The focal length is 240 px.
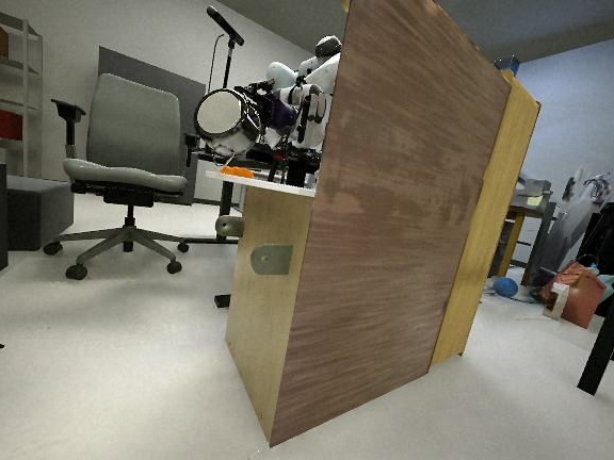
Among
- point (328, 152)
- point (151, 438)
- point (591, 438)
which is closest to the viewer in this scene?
point (328, 152)

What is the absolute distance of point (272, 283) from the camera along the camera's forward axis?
0.57 meters

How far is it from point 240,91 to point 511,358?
1.48m

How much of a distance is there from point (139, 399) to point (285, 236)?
53.6 centimetres

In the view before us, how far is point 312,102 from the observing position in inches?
24.25

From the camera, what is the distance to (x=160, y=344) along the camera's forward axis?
2.555ft

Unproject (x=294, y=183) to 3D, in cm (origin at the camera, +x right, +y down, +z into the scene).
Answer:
(-5.6, -21.3, 111.2)

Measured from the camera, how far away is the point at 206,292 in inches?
46.17

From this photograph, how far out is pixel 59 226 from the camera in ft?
4.97

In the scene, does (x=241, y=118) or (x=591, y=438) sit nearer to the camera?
(x=241, y=118)

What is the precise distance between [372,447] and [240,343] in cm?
42.3

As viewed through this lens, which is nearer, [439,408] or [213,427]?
[213,427]

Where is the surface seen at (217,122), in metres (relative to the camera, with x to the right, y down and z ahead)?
(-0.174, -0.209, 0.473)

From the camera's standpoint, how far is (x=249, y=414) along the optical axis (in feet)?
1.97

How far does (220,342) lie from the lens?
33.09 inches

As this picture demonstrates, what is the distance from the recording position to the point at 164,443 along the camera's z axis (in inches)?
19.87

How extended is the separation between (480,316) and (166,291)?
5.816 feet
